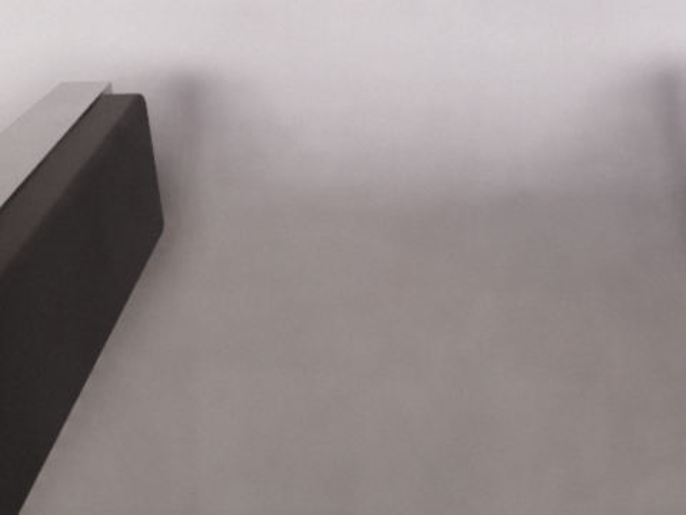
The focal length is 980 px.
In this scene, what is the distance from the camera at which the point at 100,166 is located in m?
0.068

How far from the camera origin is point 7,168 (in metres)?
0.065

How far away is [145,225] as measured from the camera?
0.258 feet

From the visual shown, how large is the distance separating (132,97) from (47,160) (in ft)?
0.042

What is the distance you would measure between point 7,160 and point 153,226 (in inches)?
0.67

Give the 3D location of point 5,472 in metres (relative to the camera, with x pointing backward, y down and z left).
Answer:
(-0.053, 0.011, 0.018)

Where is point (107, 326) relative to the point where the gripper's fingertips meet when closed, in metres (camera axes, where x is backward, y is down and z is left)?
(0.011, 0.013, 0.024)

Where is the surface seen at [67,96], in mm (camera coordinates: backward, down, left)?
(-77, -12, 21)

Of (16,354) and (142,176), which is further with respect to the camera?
(142,176)

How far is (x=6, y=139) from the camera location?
2.73 inches

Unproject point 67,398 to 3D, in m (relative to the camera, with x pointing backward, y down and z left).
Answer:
(-0.062, 0.009, 0.017)

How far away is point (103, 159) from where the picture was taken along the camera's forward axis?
69mm

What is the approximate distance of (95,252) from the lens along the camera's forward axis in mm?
67

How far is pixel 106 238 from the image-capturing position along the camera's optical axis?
0.069 metres

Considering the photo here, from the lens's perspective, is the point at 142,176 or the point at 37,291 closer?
the point at 37,291

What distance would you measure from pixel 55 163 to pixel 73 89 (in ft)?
0.048

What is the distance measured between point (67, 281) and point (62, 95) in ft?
0.071

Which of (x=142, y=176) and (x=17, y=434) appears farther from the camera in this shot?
(x=142, y=176)

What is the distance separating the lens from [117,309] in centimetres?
7.2

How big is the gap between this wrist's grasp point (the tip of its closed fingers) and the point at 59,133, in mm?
29

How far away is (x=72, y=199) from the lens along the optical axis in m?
0.063
